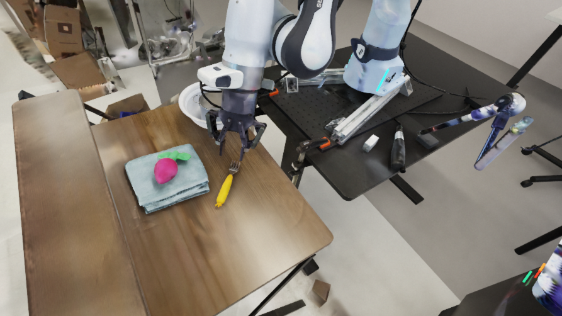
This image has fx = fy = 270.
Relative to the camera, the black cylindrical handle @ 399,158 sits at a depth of 75.4 cm.
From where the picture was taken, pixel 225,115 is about 60.4 cm away.
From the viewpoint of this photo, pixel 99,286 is 39.5 cm away.
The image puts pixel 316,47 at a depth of 46.6 cm.
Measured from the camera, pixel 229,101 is 56.3 cm away.
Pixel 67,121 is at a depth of 60.1 cm.
